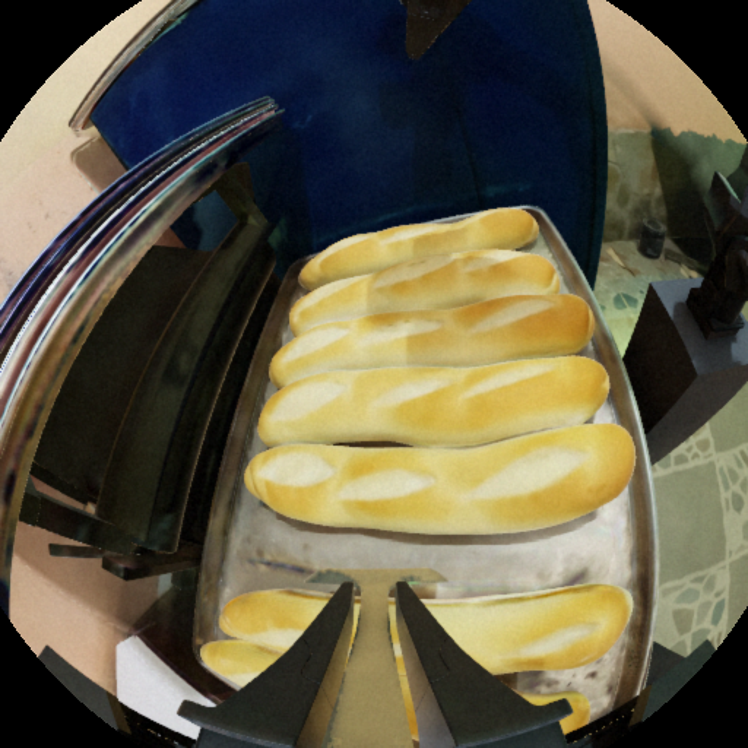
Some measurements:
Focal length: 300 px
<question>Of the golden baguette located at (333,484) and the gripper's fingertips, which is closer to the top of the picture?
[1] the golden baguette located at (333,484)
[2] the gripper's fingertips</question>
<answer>1</answer>
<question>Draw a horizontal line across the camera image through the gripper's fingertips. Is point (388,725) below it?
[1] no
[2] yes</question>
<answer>2</answer>
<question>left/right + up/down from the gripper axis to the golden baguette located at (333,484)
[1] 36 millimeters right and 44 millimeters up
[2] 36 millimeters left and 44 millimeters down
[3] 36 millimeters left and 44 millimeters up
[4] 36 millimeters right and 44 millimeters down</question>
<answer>2</answer>
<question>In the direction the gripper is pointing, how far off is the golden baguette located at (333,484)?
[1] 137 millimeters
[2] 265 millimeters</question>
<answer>1</answer>
